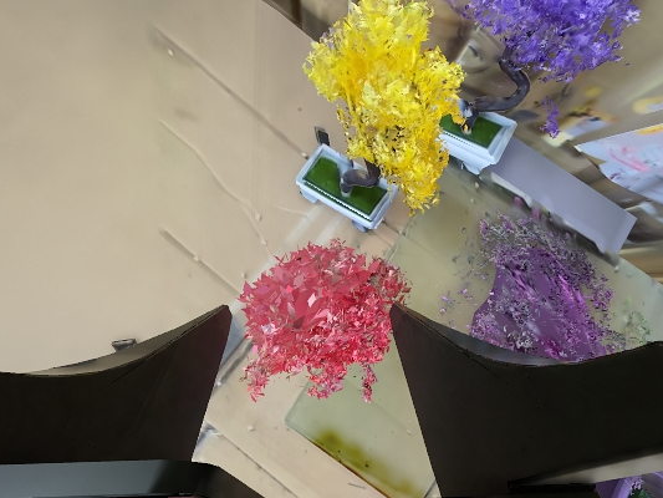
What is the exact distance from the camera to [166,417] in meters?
0.09

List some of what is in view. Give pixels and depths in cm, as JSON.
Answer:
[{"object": "purple bonsai", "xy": [482, 126], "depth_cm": 33.1}, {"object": "yellow bonsai", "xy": [367, 57], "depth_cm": 14.9}, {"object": "red bonsai", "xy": [321, 295], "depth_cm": 10.5}]

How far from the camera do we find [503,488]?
0.07 metres

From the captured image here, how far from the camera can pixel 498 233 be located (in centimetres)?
33.8

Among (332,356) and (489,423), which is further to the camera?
(332,356)

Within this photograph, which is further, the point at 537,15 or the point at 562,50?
the point at 562,50

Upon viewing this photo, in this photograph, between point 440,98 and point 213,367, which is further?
point 440,98

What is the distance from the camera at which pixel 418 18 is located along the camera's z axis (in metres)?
0.13

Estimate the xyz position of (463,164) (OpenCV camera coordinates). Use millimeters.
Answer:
(167, -106, 349)

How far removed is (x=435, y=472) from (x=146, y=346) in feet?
0.37

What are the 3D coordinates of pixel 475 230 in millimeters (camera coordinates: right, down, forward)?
(182, -22, 348)

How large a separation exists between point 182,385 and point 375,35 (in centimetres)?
17.6

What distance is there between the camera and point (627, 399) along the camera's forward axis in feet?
0.13

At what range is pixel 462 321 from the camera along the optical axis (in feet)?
1.09

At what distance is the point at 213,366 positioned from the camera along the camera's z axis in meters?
0.12

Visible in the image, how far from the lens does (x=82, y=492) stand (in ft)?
0.08

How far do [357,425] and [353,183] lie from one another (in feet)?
0.88
